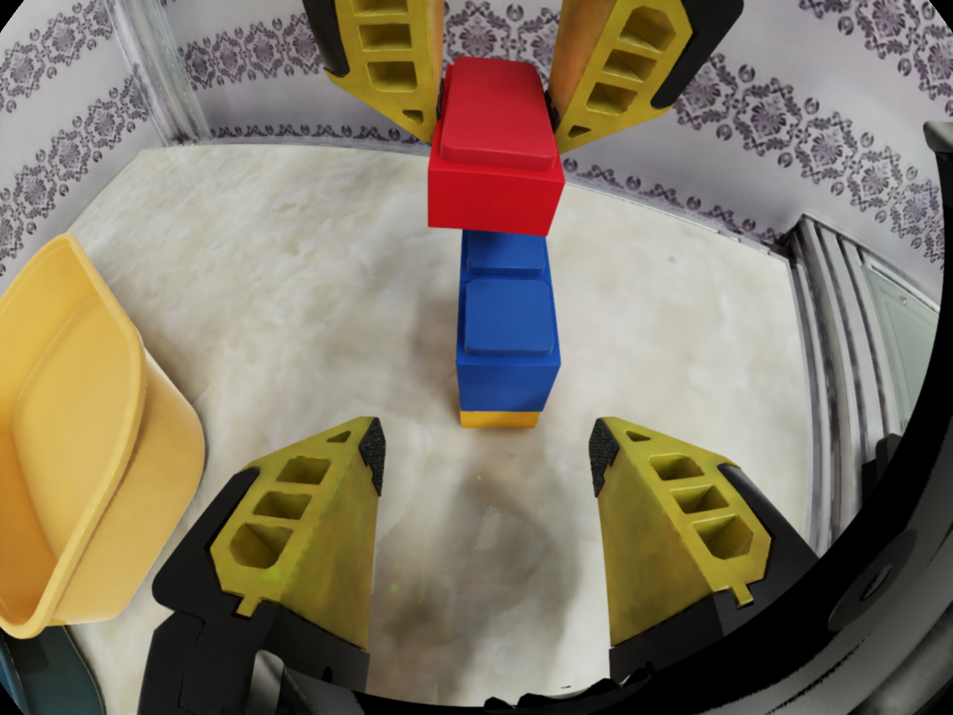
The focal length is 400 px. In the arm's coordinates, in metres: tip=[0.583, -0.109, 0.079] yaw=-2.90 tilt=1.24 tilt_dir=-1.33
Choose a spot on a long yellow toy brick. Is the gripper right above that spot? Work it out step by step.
Long yellow toy brick: pixel (487, 420)
Spot straight below the gripper: (485, 475)
Gap right in the picture ~ 0.001 m
Gap up in the picture ~ 0.021 m
Picture right, in the arm's axes = (cos(yaw), sin(yaw)) = (cos(-2.90), sin(-2.90)) = (-0.971, -0.239)
Picture up, in the arm's axes = (-sin(yaw), cos(yaw)) = (0.239, -0.971)
Move = gap right * picture right + gap up * picture up = 0.001 * (-0.971, -0.239) + 0.021 * (0.239, -0.971) = (0.004, -0.021) m
Target = tip + move = (0.583, -0.109) + (0.004, -0.021) = (0.587, -0.130) m
Distance to move = sqrt(0.004**2 + (-0.021)**2) = 0.021 m
Lined up (within 0.02 m)? 0.021 >= 0.02, so no
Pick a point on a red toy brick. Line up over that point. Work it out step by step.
Red toy brick: pixel (500, 138)
Spot straight below the gripper: (485, 475)
Gap right in the picture ~ 0.003 m
Gap up in the picture ~ 0.049 m
Picture right, in the arm's axes = (cos(yaw), sin(yaw)) = (cos(-2.90), sin(-2.90)) = (-0.971, -0.239)
Picture up, in the arm's axes = (-sin(yaw), cos(yaw)) = (0.239, -0.971)
Move = gap right * picture right + gap up * picture up = 0.003 * (-0.971, -0.239) + 0.049 * (0.239, -0.971) = (0.009, -0.048) m
Target = tip + move = (0.583, -0.109) + (0.009, -0.048) = (0.592, -0.157) m
Distance to move = sqrt(0.009**2 + (-0.048)**2) = 0.049 m
Lined up to begin with (within 0.02 m)? 0.049 >= 0.02, so no
